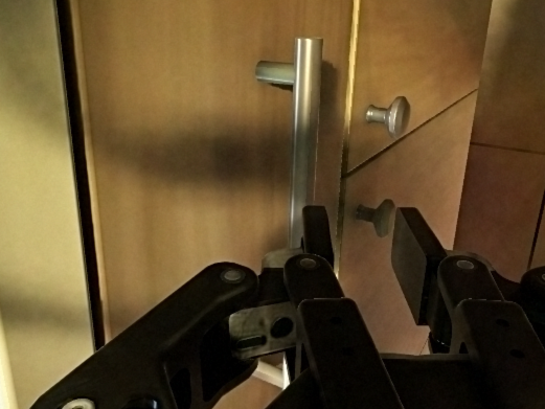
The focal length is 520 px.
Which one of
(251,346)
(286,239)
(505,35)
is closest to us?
(251,346)

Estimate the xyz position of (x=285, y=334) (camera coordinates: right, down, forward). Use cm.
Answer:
(0.3, 3.2, 12.6)

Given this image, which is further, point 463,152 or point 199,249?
point 463,152

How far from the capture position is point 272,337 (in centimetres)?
12.5

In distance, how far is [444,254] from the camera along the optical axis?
5.38 inches

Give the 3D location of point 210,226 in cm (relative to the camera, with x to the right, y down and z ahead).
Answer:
(-2.7, 1.0, 22.6)

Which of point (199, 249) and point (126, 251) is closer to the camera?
point (126, 251)

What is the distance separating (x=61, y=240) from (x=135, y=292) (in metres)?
0.044

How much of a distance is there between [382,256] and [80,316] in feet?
1.201

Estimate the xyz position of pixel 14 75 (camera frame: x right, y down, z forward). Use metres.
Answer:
(-0.066, -0.033, 0.131)

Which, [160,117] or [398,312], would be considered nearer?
[160,117]

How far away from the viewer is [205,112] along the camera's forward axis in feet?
0.676

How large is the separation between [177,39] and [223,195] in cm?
7.3

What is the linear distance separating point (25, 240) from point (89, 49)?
58mm

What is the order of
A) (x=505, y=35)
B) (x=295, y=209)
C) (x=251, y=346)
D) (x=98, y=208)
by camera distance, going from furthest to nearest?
(x=505, y=35), (x=295, y=209), (x=98, y=208), (x=251, y=346)

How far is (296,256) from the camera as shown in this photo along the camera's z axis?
0.129 m

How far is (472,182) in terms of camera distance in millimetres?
975

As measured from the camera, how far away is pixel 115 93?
0.536 feet

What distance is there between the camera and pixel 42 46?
136 mm

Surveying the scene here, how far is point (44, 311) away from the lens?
15.5 cm

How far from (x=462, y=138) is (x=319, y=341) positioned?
0.745 meters

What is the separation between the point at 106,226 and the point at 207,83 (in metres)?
0.070

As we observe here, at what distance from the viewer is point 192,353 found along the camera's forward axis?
10.5 cm
